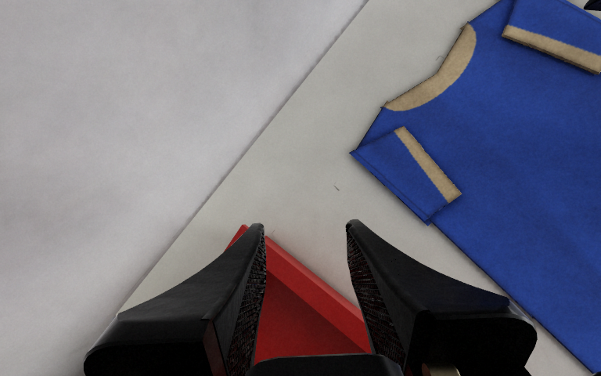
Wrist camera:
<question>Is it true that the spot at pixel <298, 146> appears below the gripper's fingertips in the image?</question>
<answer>No.</answer>
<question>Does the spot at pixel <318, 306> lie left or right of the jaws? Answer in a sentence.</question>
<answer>The lateral correction needed for the spot at pixel <318, 306> is to the right.</answer>
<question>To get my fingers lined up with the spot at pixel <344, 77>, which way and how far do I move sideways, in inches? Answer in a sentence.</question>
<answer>The lateral move that lines the hand up with the spot at pixel <344, 77> is 2.5in right.</answer>
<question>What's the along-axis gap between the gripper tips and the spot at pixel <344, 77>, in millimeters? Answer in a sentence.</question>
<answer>Along where the gripper points, the separation between its tips and the spot at pixel <344, 77> is 265mm.</answer>
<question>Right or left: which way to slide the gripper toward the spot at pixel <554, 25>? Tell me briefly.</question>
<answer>The spot at pixel <554, 25> lies to the gripper's right.</answer>
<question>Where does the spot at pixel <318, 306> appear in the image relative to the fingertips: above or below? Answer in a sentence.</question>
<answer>The spot at pixel <318, 306> appears below the fingertips in the image.</answer>
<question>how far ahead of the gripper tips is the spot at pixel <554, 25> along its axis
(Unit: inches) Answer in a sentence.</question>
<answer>The along-axis distance from the fingertips to the spot at pixel <554, 25> works out to 8.6in.</answer>
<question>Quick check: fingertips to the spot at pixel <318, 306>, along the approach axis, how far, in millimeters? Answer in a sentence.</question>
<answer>Measured along the approach axis, the fingertips are short of the spot at pixel <318, 306> by 75mm.</answer>
